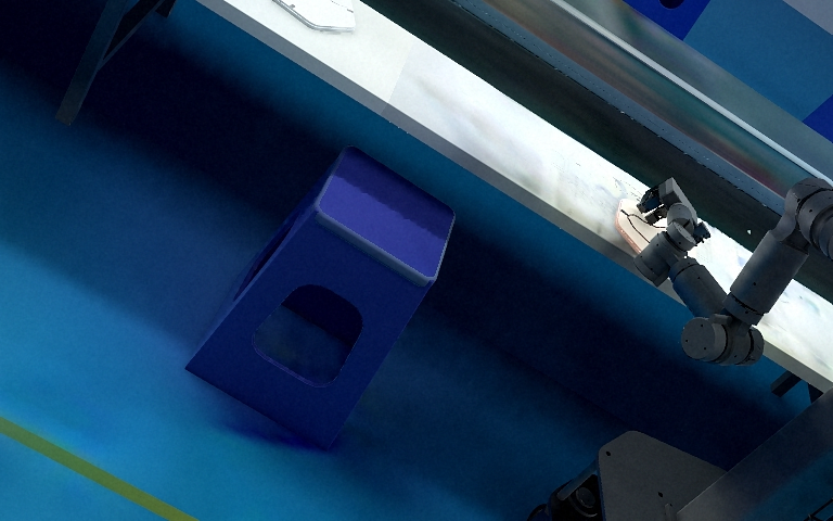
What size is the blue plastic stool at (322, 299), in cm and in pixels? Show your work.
True size ≈ 62.2 cm
Edges: (253, 409), (401, 175)
Size in the image = √((401 − 253)² + (409 − 175)²) = 277 px
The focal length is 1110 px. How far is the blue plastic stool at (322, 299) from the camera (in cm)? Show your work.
Distance = focal length × true size ÷ size in the image = 1110 × 62.2 ÷ 277 = 249.2 cm
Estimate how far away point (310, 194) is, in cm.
247.4
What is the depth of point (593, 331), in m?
3.48
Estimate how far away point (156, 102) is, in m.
3.08
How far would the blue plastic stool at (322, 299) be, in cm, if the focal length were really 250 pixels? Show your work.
Distance = focal length × true size ÷ size in the image = 250 × 62.2 ÷ 277 = 56.1 cm
